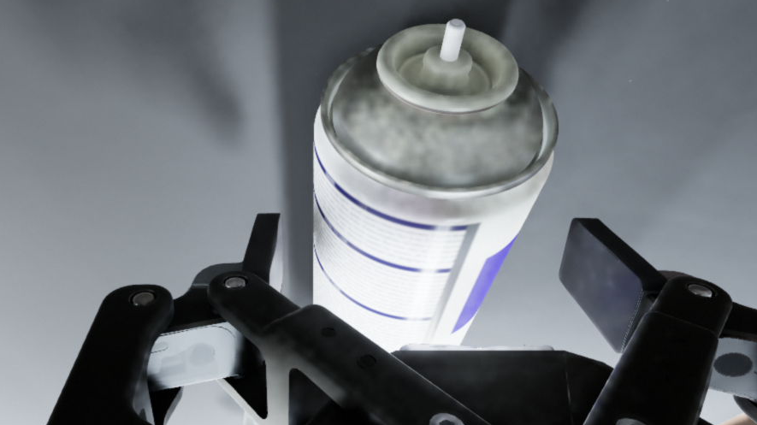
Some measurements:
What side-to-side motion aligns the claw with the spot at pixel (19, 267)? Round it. Left: 7 inches
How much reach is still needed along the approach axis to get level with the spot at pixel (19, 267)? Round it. 2 inches
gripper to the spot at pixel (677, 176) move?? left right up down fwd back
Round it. Right: 4 inches, up: 0 inches, forward: 1 inch
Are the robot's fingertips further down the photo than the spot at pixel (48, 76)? Yes
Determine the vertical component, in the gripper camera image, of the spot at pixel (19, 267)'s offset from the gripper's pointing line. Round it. Down: 2 inches
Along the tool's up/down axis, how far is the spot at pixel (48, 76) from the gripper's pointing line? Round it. Up: 2 inches
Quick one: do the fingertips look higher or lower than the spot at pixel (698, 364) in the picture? Higher
